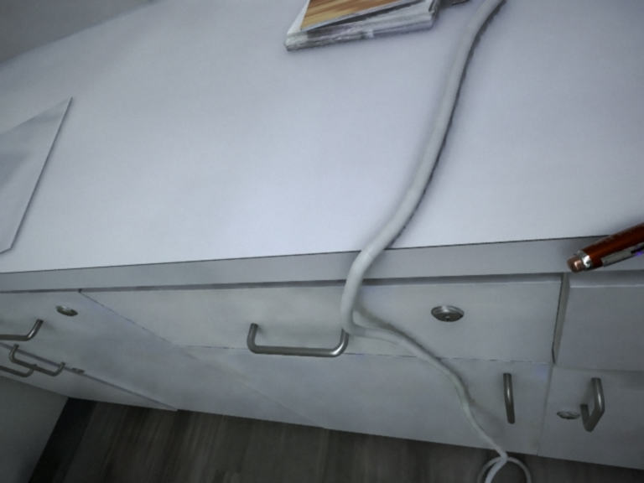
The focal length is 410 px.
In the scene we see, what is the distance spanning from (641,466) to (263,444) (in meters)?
0.835

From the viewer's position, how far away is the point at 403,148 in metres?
0.304

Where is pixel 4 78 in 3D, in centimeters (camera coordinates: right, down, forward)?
(-65.7, -33.7, 85.2)

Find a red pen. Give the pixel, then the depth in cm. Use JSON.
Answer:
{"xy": [615, 246], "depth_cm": 19.7}

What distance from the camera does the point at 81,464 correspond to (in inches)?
51.38

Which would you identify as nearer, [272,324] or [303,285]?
[303,285]

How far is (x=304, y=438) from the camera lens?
1.088 meters

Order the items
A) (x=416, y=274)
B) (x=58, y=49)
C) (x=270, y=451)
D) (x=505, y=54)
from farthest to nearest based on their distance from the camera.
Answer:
(x=270, y=451)
(x=58, y=49)
(x=505, y=54)
(x=416, y=274)

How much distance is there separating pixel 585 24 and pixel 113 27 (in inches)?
30.41

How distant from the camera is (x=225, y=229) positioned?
330mm

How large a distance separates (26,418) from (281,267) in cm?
134.8

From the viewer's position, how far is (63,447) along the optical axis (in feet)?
4.307

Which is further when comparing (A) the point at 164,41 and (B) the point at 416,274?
(A) the point at 164,41

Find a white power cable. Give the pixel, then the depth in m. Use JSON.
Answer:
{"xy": [463, 396], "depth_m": 0.463}

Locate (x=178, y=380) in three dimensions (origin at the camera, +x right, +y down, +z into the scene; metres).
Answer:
(-0.273, 0.263, 0.781)

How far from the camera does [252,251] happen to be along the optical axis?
0.304 metres

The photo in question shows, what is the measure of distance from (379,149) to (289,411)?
70.4 cm

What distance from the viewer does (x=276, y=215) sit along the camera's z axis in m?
0.316

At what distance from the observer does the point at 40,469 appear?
1247mm
